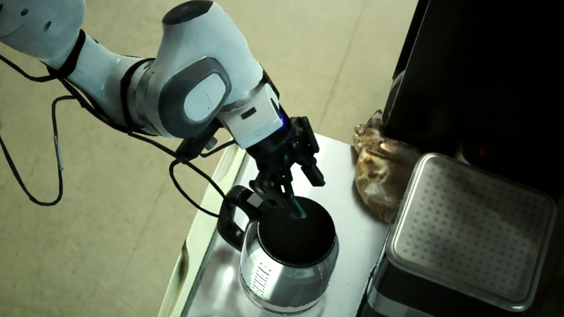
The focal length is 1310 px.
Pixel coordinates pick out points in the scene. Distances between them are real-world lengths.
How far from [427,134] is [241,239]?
37.9 cm

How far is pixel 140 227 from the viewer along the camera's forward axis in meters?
3.095

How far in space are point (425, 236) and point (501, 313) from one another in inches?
5.58

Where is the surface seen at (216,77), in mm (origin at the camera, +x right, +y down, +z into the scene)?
(-82, -102, 1648)

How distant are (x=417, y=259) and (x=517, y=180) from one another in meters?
0.409

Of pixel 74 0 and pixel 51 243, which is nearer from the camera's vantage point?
pixel 74 0

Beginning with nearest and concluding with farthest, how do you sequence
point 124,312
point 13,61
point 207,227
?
point 207,227
point 124,312
point 13,61

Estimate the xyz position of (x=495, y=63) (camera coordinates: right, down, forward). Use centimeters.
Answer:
(33.2, -14.7, 204.1)

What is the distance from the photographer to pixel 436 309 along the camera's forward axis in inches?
70.08

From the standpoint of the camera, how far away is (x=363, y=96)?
11.221 feet

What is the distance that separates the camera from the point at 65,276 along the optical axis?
2.992 meters

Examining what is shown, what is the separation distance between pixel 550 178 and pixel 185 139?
0.728 meters

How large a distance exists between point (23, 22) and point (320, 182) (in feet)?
1.822

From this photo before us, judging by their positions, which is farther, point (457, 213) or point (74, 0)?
point (457, 213)

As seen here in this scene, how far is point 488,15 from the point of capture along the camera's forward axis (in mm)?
1964

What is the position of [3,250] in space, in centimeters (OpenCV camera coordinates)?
(-64.0, 21.1, 300.7)

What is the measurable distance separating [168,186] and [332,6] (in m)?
0.757

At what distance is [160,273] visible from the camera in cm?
303.2

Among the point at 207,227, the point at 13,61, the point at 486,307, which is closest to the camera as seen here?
the point at 486,307

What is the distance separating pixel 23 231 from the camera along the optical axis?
9.981 ft

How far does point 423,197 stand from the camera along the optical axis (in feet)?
5.877

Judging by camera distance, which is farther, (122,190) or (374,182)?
(122,190)

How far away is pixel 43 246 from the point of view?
3028mm
